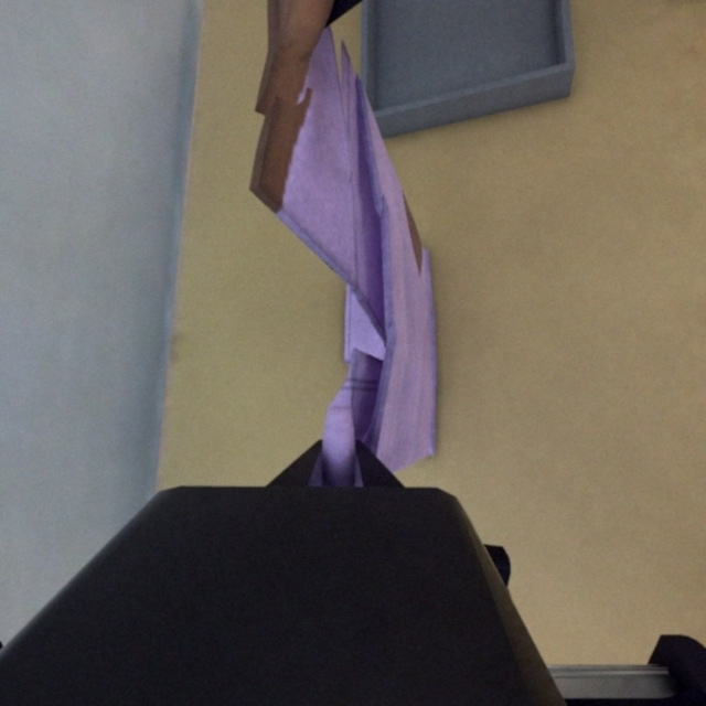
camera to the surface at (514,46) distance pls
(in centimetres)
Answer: about 46.4 centimeters
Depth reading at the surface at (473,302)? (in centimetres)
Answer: about 43.7 centimeters
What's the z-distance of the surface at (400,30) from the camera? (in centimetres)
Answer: about 52.0 centimeters
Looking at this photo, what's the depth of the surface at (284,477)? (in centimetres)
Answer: about 13.2 centimeters
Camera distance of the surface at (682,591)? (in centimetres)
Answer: about 34.0 centimeters
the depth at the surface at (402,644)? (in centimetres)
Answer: about 2.5 centimeters
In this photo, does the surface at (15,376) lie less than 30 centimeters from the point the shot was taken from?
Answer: no
